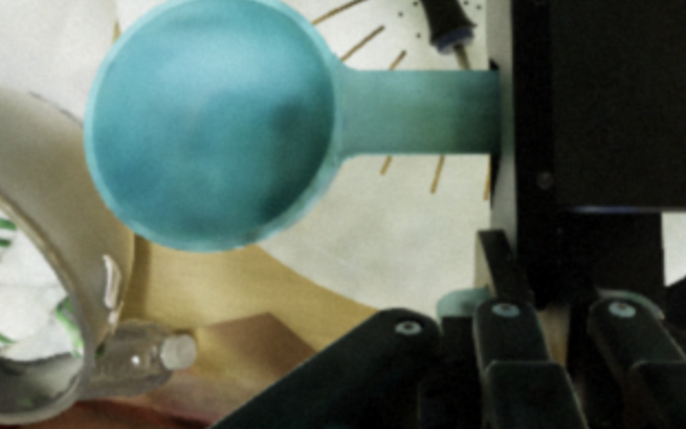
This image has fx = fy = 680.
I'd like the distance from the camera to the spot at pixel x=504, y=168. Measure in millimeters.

Maybe 160 millimeters.

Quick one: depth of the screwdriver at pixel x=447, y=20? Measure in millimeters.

I'd say 311 millimeters.

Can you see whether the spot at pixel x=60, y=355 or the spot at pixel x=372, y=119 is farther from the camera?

The spot at pixel x=60, y=355, it's more distant.

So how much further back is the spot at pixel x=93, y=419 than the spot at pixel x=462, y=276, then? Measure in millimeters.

Around 484 millimeters deeper.

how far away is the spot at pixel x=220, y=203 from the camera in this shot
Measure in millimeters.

Depth: 207 millimeters.

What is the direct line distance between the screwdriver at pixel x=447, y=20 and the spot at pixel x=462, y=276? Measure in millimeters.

Best guess: 120 millimeters.

